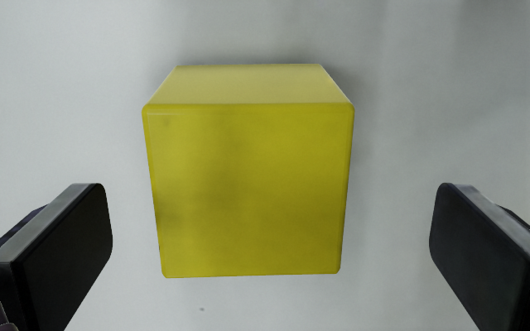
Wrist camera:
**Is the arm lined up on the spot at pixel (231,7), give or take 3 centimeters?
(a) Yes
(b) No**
b

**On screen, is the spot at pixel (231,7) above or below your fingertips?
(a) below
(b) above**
b

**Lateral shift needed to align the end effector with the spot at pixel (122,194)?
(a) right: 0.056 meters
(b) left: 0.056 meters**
b

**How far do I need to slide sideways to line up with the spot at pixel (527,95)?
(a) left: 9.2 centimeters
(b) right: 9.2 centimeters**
b

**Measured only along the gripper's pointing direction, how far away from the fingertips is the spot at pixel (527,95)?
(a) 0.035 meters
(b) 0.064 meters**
a

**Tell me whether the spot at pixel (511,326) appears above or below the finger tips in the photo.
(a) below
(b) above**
a

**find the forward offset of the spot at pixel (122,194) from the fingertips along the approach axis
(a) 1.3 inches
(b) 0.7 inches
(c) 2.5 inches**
a

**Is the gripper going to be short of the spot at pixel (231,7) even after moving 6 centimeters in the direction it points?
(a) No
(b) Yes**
a

